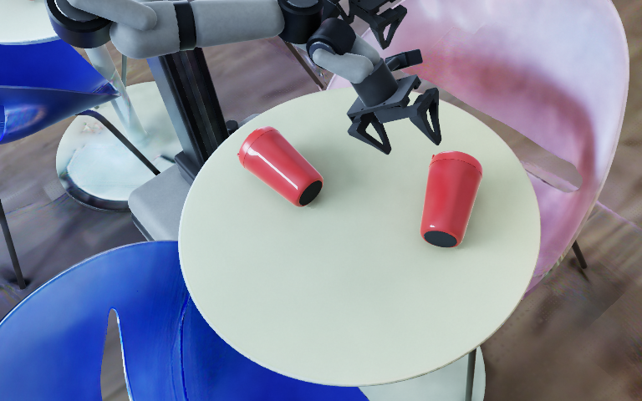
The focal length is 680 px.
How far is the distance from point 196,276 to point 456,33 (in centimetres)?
76.2

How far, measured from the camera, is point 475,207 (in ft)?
3.646

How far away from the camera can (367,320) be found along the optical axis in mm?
1011

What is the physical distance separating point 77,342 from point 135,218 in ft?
2.623

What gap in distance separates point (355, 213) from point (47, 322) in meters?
0.528

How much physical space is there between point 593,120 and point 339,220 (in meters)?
0.525

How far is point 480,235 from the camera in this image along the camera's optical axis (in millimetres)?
1079

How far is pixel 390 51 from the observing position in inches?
56.24

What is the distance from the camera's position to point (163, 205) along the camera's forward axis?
1805mm

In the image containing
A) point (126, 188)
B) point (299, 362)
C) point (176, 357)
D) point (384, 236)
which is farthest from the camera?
point (126, 188)

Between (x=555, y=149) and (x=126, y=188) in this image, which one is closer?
(x=555, y=149)

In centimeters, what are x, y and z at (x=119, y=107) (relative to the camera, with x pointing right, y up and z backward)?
(-60.8, 28.1, -203.5)

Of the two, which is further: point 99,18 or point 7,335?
point 7,335

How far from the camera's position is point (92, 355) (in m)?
1.174

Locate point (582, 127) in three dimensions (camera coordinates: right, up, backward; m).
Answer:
(0.508, 0.142, -1.314)

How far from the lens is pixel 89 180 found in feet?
6.937

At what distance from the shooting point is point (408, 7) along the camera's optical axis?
1394 millimetres

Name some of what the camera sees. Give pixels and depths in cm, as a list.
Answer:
- red tumbler [456,190]: 104.1 cm
